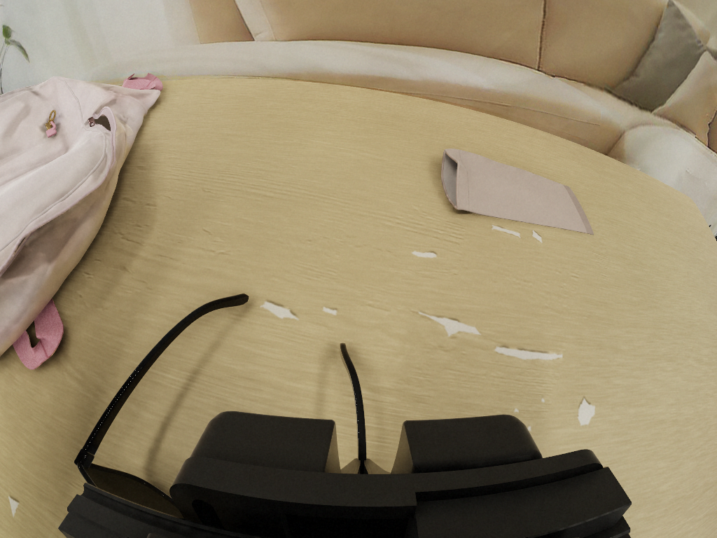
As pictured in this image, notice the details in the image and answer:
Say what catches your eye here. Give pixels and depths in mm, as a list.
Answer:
- pale pink pouch (538, 193): 315 mm
- dark glasses (113, 485): 112 mm

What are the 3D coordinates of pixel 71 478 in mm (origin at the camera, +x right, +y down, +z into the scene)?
(-189, 138, 130)

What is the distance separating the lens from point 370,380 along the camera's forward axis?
0.655 feet

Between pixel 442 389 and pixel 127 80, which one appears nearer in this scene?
pixel 442 389

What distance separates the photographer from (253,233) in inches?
10.26

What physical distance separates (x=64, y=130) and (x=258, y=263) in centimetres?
34.9

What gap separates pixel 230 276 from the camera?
235 millimetres

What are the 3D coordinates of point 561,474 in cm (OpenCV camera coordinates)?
(2.7, 2.7, 3.2)

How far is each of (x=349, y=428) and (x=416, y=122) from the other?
0.357m

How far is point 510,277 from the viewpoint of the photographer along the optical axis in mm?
256

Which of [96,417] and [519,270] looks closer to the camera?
[96,417]

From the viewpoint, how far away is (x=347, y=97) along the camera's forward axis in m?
0.418

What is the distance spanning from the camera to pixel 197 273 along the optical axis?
0.767 feet

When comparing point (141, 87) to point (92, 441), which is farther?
point (141, 87)

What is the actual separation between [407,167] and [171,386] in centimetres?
28.7

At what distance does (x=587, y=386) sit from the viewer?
0.662ft

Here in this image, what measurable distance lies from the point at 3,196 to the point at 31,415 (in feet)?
0.571

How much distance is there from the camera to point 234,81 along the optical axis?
1.443 ft
